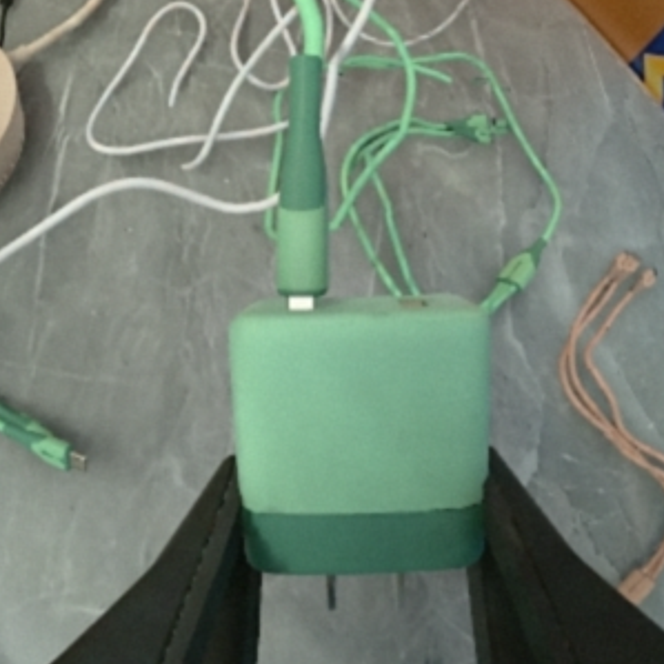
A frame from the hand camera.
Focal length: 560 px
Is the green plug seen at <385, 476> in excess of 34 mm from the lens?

Yes

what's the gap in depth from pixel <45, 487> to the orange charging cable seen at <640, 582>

48 mm

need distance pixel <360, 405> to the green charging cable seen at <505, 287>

201 mm

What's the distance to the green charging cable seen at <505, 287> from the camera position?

264 mm

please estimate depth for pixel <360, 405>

82 mm

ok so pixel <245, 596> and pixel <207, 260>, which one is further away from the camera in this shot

Pixel <207, 260>

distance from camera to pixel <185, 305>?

229 mm

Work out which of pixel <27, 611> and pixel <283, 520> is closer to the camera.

Pixel <283, 520>

